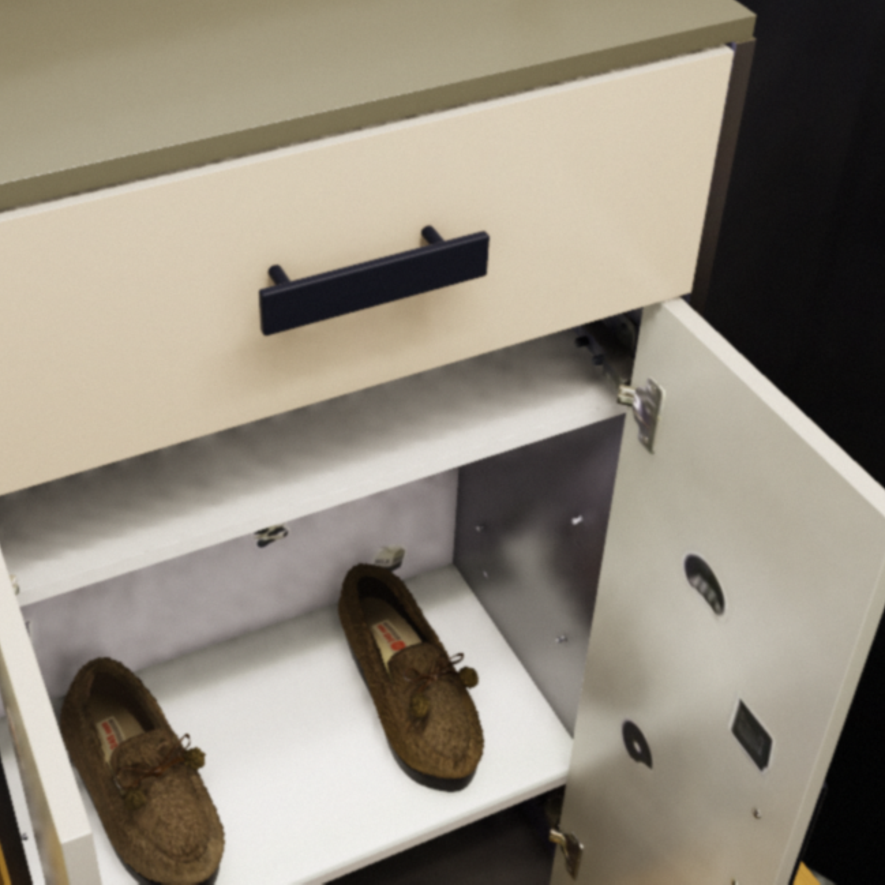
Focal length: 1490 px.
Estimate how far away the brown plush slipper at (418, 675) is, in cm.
145.3
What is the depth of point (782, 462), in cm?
93.1
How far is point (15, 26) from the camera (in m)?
0.87
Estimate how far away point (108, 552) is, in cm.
99.3
